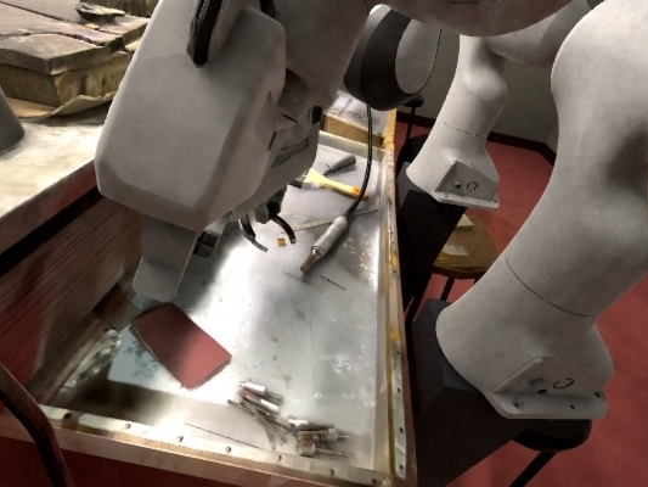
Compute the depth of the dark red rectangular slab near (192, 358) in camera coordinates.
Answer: Roughly 41.5 centimeters from the viewpoint.
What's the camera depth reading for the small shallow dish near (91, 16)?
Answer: It's 42.2 centimeters away.
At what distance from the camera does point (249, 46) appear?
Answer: Approximately 10.3 centimeters.
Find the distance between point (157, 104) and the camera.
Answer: Estimated at 9.9 centimeters.
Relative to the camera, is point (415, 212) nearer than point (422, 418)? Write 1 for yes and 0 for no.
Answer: 0
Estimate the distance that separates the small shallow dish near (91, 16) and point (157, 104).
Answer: Just about 45.9 centimeters.
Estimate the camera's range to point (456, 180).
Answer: It's 74.4 centimeters away.
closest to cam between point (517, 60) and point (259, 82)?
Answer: That would be point (259, 82).
